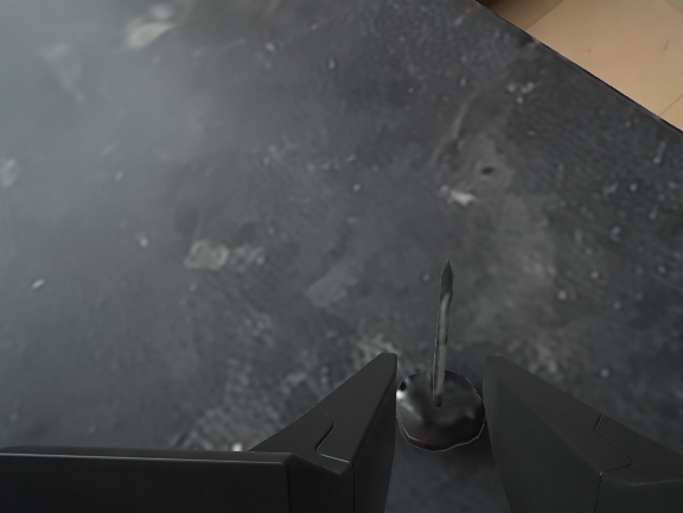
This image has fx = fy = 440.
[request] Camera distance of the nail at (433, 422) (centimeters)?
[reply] 12.9 centimeters from the camera.
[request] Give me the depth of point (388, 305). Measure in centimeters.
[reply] Close to 15.7 centimeters.
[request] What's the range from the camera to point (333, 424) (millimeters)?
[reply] 68 millimeters, roughly.
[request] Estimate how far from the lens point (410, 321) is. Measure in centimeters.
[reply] 15.4 centimeters from the camera.
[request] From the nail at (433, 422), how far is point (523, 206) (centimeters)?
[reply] Straight line: 8.6 centimeters.
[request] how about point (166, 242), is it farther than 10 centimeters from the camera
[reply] yes
